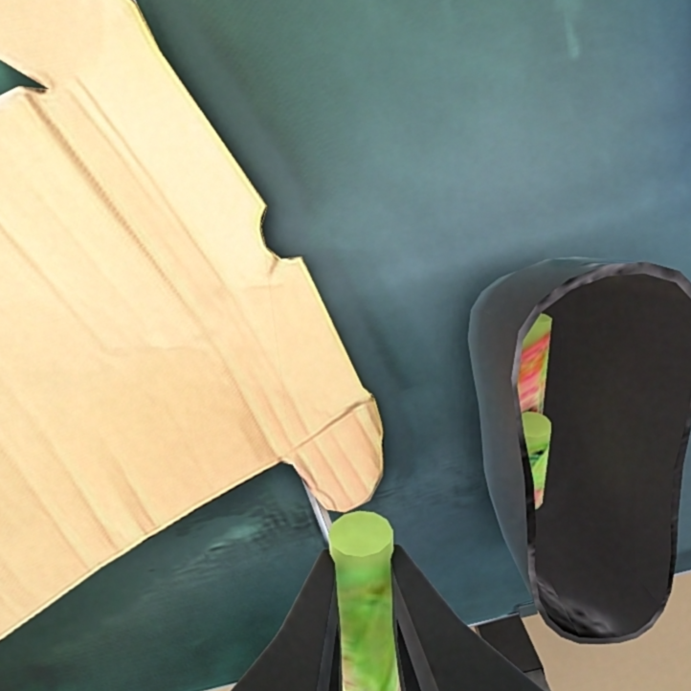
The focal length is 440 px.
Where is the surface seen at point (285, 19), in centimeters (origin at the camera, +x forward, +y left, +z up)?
(15.4, 2.1, 11.2)

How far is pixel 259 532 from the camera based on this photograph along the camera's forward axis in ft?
0.709

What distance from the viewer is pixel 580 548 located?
0.189 meters

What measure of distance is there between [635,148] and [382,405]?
5.55 inches

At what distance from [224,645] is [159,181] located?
23.5cm

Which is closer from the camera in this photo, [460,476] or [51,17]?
[51,17]

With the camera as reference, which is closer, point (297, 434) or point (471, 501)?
point (297, 434)

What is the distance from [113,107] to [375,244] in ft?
0.332

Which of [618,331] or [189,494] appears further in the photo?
[189,494]

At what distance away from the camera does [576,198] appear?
0.569 ft

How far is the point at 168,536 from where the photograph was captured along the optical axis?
216mm

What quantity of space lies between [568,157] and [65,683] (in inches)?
14.22

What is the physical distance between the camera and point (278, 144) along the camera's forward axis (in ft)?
0.542

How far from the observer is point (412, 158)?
0.168 m

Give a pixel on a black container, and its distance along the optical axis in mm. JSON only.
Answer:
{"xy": [568, 547], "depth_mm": 192}

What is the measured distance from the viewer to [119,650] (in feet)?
0.776

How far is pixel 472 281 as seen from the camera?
182 mm

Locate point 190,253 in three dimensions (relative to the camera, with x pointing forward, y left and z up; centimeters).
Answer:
(16.3, 5.7, 3.4)
